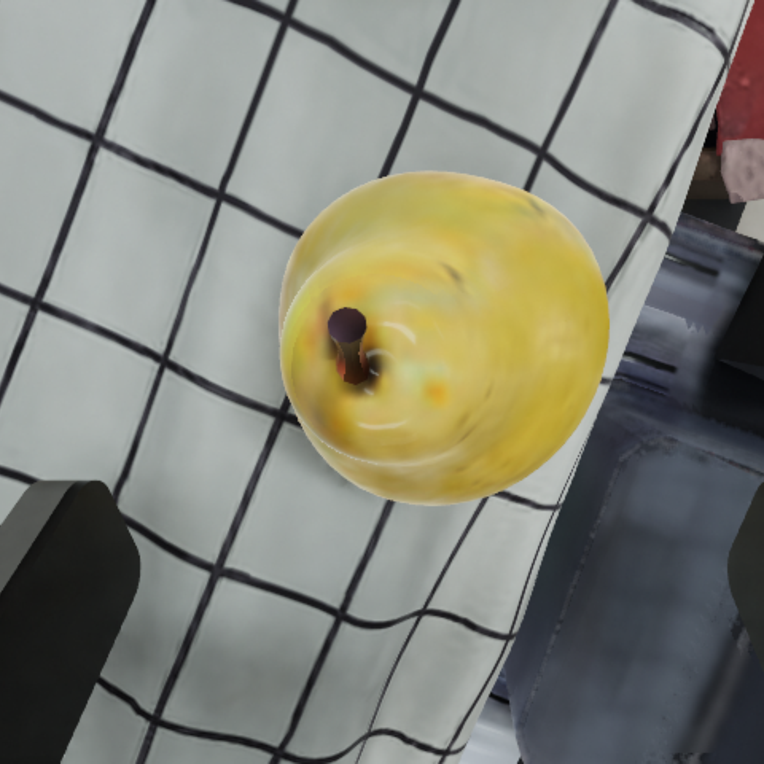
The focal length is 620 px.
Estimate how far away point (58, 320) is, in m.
0.17
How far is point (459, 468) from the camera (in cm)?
11.7
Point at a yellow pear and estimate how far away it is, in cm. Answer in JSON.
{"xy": [491, 306], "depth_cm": 9.7}
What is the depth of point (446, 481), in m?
0.12
